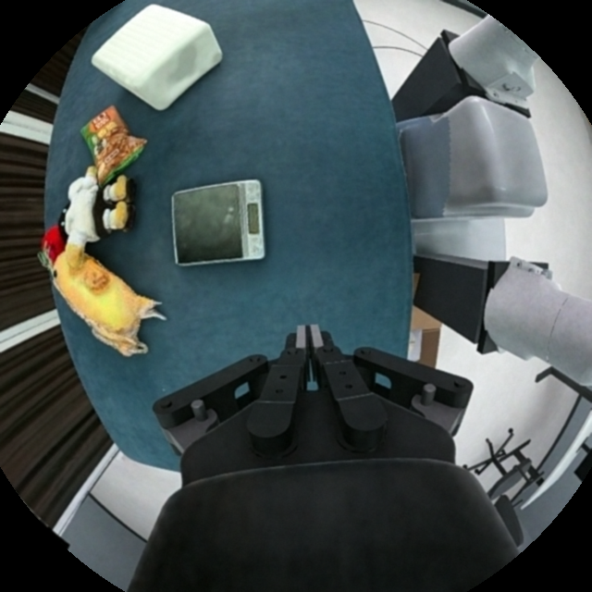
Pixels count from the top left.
(1) Check: the point at (507, 341) nearer than 19 centimetres to camera? True or false?
Solution: False.
(2) For the white container @ (161, 80) and the colourful snack bag @ (108, 141), whose distance to the camera is larger? Use a full sentence.
Solution: From the camera's viewpoint, the farther of the white container @ (161, 80) and the colourful snack bag @ (108, 141) is the colourful snack bag.
(3) Depth check: is the yellow plush toy @ (81, 285) in front of the point at (389, 404) from the camera's point of view? True or false?
Solution: False.
(4) From the camera's point of view, which is nearer: the digital scale @ (200, 237) or the point at (496, 244)? Use a full sentence.
Solution: Between the point at (496, 244) and the digital scale @ (200, 237), the nearer to the camera turns out to be the digital scale @ (200, 237).
